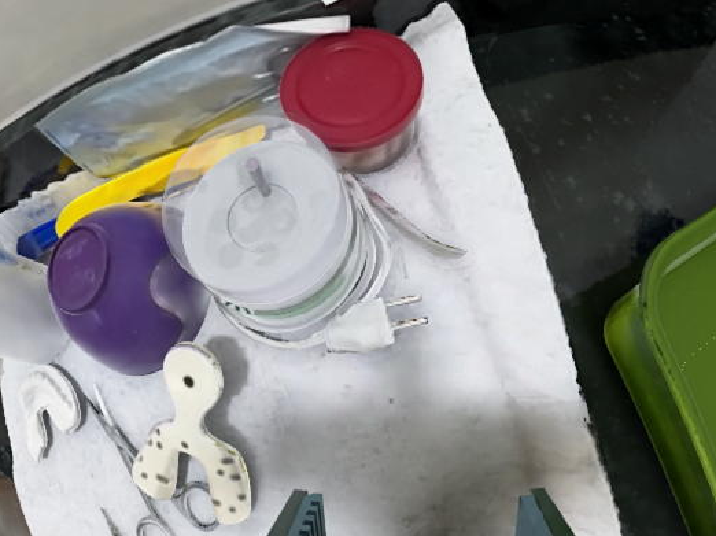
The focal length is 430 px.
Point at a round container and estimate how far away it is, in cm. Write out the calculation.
Position in the image: (373, 329)
Edges: (245, 335), (389, 242)
Size in the image = sqrt((389 - 245)**2 + (335 - 242)**2) = 171 px
Actual size ~ 9.1 cm
Distance = focal length * actual size / size in the image = 430 * 9.1 / 171 = 22.9 cm
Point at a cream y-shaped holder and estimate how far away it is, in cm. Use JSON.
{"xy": [158, 451], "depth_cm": 18.3}
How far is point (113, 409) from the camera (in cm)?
20.9
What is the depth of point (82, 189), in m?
0.24
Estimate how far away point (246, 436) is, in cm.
20.7
